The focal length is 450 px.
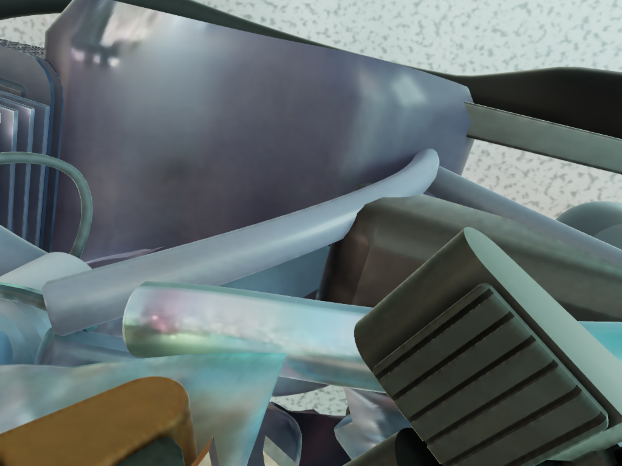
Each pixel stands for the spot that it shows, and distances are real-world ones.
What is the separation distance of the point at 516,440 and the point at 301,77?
12.33 inches

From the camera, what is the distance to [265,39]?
0.341 m

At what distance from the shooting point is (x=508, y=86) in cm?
50.4

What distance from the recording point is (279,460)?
0.076m

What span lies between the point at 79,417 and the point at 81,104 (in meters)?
0.306

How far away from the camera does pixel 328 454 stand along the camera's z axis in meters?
0.316

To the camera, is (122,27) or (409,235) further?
(122,27)

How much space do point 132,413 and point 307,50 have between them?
309mm

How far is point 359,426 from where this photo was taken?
0.171m

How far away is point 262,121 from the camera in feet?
1.138

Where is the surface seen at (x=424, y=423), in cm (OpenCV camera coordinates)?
(1.5, 2.5, 6.0)

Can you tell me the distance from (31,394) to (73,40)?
26.2 cm

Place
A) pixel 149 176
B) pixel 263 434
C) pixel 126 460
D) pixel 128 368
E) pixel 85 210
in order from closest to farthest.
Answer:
1. pixel 126 460
2. pixel 128 368
3. pixel 263 434
4. pixel 85 210
5. pixel 149 176

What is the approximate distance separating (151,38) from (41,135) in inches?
3.98

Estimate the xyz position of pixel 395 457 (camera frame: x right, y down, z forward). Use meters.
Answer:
(0.012, 0.033, 0.066)

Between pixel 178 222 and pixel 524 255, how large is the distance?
260mm

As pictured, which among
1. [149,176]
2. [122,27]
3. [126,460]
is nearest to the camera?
[126,460]

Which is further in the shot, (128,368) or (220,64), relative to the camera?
(220,64)

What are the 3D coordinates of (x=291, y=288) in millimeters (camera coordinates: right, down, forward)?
(-13, 38, 309)

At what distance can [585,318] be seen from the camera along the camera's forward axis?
22.7cm

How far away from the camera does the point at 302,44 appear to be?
337 mm

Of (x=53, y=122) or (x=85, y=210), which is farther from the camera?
(x=53, y=122)

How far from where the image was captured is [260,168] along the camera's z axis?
1.174 ft
